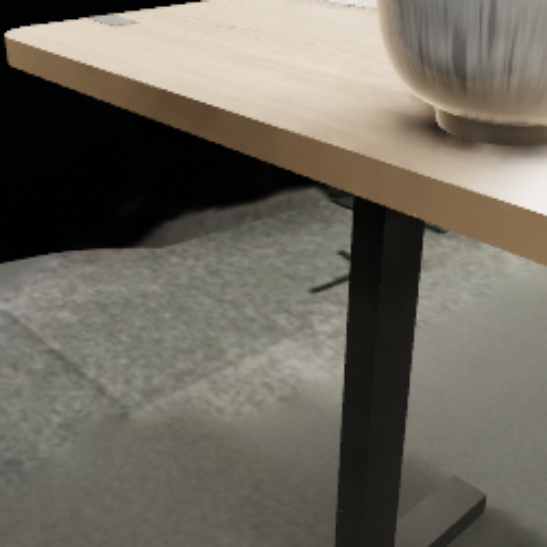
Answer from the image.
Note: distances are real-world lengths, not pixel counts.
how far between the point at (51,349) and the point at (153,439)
Approx. 30.5 centimetres
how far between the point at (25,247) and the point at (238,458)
Approx. 75.5 centimetres
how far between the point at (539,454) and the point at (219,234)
Approx. 86.9 centimetres
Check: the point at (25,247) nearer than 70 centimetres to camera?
Nope
